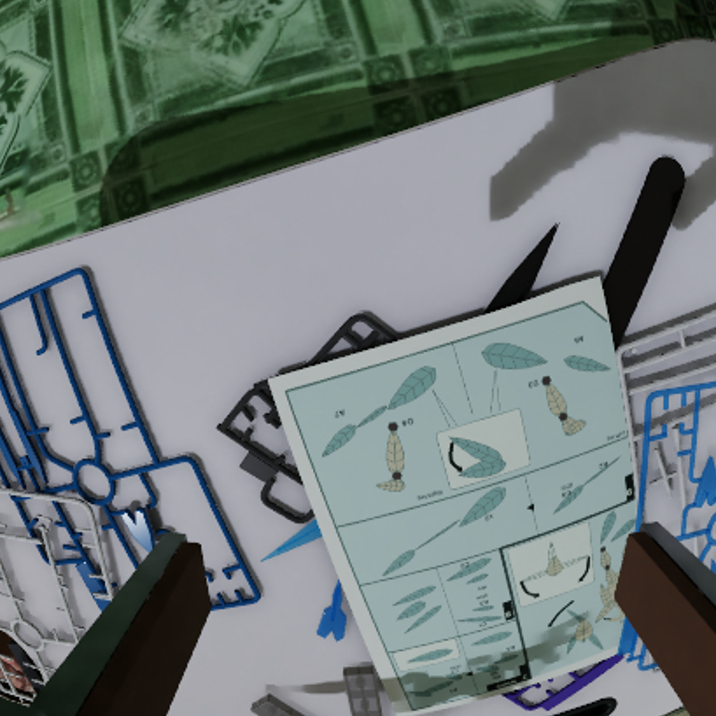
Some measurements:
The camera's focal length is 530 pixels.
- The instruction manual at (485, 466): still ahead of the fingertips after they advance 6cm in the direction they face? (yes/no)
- yes
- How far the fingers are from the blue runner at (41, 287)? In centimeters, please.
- about 21.5cm
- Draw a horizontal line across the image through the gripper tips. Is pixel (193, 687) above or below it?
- below
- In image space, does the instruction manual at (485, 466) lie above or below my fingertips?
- above
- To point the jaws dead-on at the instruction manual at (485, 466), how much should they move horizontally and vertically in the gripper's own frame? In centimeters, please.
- right by 4.1cm, then down by 3.6cm
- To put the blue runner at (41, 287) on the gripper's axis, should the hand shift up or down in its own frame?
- up
